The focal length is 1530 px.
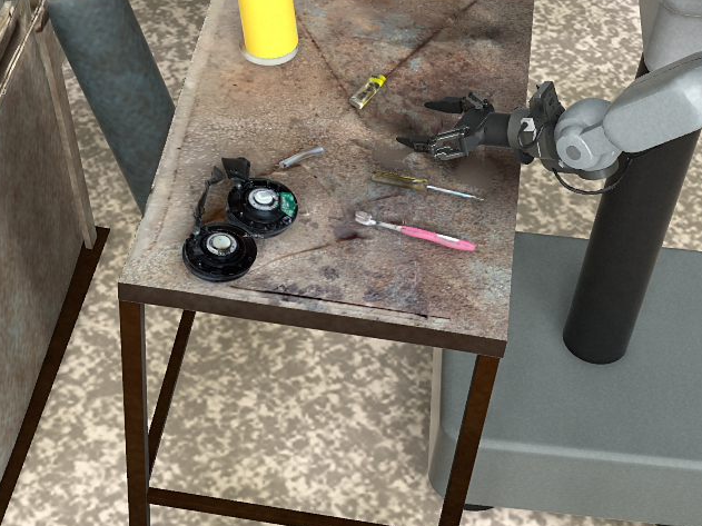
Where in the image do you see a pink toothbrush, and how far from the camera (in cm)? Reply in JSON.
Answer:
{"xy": [452, 242], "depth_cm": 234.9}

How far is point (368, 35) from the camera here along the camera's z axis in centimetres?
268.9

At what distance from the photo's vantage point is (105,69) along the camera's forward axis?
3198 mm

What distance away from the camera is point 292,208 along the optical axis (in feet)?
7.65

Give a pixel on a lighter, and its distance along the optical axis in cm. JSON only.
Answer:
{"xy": [377, 80], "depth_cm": 258.8}

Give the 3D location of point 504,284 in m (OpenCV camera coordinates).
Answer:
(0.232, 0.032, 2.310)

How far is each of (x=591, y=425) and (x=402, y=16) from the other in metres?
0.84

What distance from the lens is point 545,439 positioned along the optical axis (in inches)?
111.40

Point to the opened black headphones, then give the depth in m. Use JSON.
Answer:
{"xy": [274, 210], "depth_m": 2.319}

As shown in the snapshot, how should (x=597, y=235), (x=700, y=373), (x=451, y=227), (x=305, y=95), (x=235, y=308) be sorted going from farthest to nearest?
(x=700, y=373) → (x=597, y=235) → (x=305, y=95) → (x=451, y=227) → (x=235, y=308)

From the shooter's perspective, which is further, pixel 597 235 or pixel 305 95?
pixel 597 235

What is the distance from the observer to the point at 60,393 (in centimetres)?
313.3

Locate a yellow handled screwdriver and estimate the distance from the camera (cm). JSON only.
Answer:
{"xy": [383, 178], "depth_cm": 243.1}

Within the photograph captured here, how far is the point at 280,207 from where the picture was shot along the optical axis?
7.659 ft

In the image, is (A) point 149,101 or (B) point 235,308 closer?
(B) point 235,308

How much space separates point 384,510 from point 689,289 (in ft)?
2.52

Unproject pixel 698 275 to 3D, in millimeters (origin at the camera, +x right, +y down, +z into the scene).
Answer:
(713, 25, 3148)

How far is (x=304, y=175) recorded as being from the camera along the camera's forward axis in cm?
243.4

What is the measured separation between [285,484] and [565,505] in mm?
550

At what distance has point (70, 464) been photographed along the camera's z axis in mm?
3017

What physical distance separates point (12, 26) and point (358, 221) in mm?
944
